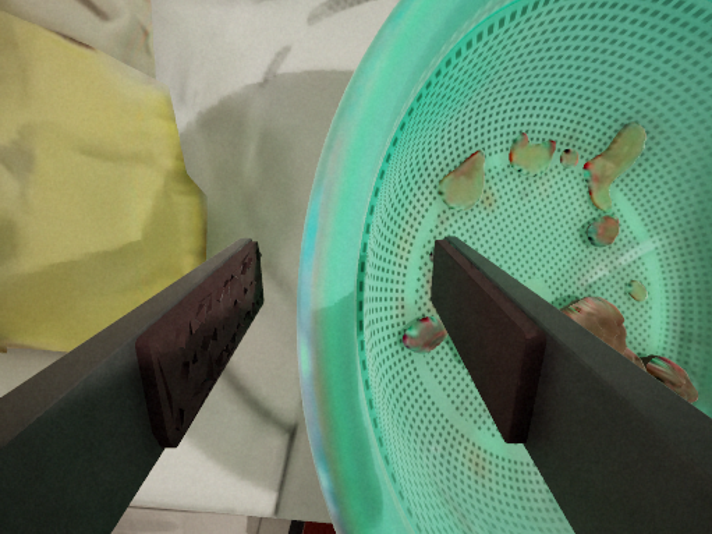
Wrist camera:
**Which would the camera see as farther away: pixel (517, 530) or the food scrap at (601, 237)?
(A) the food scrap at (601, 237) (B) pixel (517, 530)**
(A)

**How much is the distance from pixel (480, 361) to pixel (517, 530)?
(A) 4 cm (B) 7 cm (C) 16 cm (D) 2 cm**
(C)

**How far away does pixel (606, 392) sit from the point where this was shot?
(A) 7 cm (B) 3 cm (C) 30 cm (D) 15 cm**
(B)

